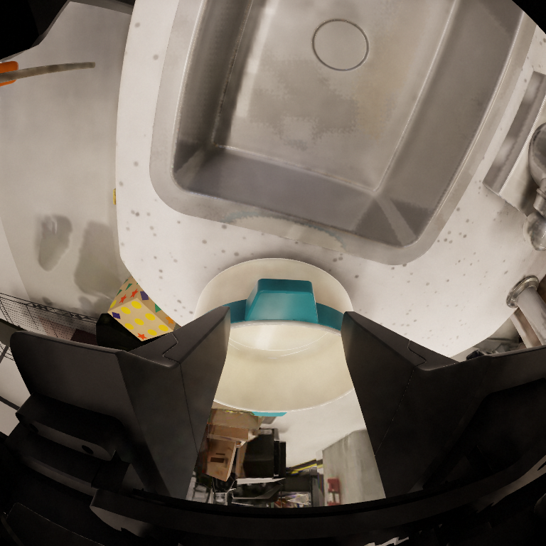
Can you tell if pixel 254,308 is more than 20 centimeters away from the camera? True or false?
false

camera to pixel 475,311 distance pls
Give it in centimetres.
That's 21.9 centimeters.

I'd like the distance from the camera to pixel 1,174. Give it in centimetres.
Somewhere near 63.8 centimeters.

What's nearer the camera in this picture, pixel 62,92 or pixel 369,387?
Pixel 369,387 is nearer the lens.

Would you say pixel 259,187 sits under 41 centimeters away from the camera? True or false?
true

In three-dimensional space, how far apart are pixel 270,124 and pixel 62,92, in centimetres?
Approximately 79.2 centimeters.

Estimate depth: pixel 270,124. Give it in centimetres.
18.3 centimeters, roughly.

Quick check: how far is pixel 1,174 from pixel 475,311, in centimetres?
Around 135.4 centimeters.

